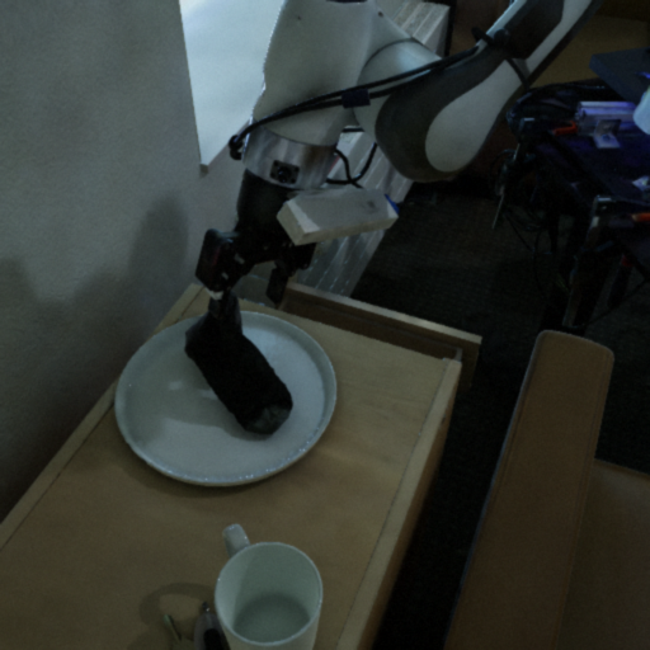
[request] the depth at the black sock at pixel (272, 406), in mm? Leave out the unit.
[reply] 851
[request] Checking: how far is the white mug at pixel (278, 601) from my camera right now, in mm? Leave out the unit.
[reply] 724
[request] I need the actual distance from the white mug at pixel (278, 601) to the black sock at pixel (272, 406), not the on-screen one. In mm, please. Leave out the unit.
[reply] 217
